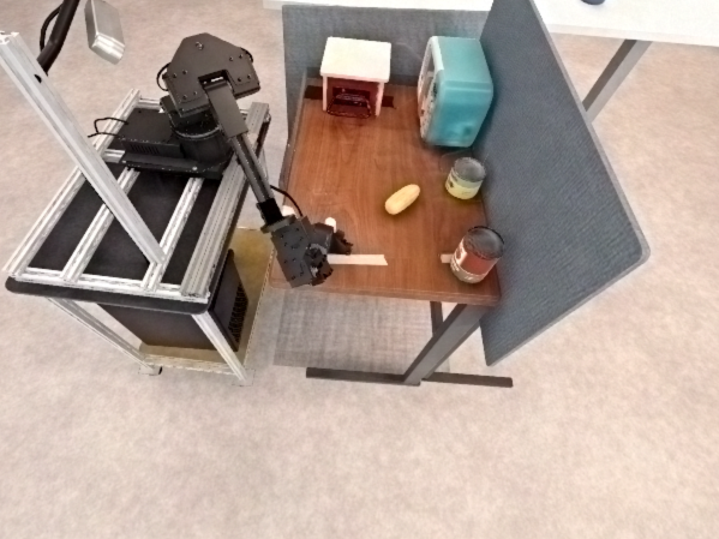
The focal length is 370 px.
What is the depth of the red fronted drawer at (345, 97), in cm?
85.6
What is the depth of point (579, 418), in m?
1.148
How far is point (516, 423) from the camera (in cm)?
113.1
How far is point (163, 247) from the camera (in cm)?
63.8
